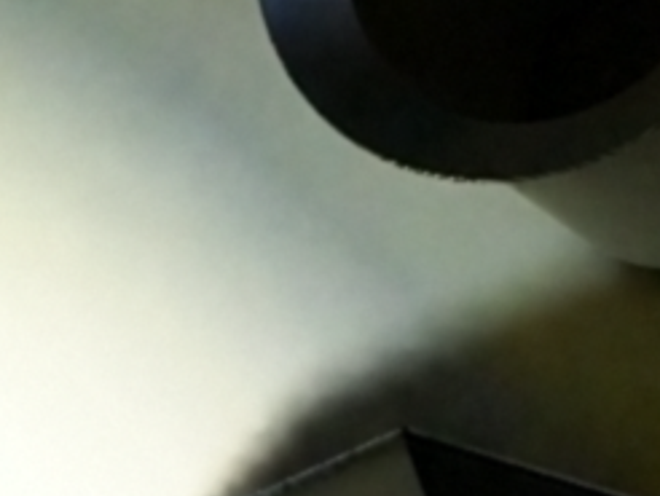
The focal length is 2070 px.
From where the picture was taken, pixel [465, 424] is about 65.3 cm away.
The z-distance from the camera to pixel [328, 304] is 67.9 cm.
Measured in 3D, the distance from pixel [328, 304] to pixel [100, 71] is 12.5 cm.
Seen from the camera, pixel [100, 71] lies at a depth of 73.0 cm.
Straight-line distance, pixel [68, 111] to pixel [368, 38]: 24.2 cm.
